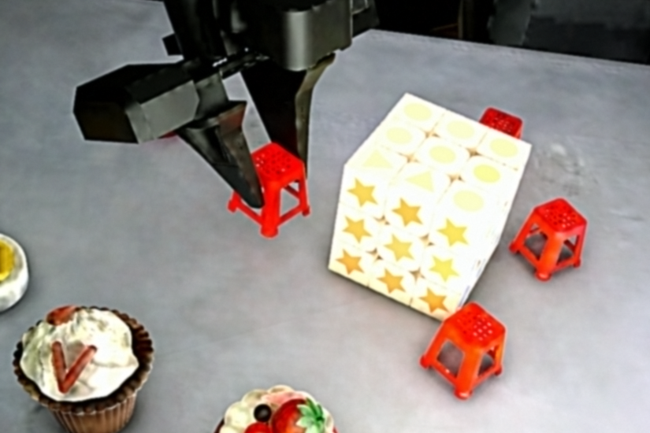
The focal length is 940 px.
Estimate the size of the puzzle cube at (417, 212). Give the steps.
Actual size ≈ 12.3 cm
Opposite edges: (383, 294), (458, 115)
Apparent size = √((458 − 383)² + (294 − 115)²) = 194 px
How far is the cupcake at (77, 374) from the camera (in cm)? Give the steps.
Actual size ≈ 6.5 cm
Opposite edges: (46, 406), (134, 318)
Apparent size = √((134 − 46)² + (406 − 318)²) = 124 px
Distance from the camera = focal length × actual size ÷ apparent size = 940 × 6.5 ÷ 124 = 49.3 cm
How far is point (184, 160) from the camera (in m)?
0.65
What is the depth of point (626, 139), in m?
0.76
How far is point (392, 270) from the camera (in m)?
0.58
